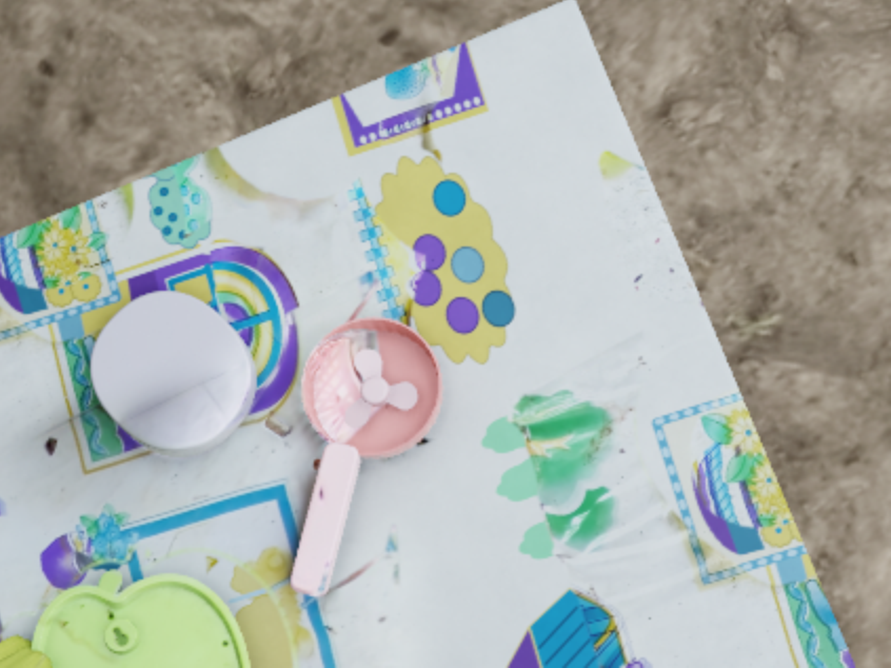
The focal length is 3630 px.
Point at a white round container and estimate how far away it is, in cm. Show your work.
Location: (159, 357)
Opposite edges: (114, 316), (231, 432)
Apparent size = √((231 − 114)² + (432 − 316)²) = 165 px
Physical size ≈ 13.0 cm
Depth = focal length × physical size ÷ apparent size = 3630 × 13.0 ÷ 165 = 286.0 cm
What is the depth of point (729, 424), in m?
2.682
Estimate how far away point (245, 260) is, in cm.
279.6
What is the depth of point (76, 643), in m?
2.729
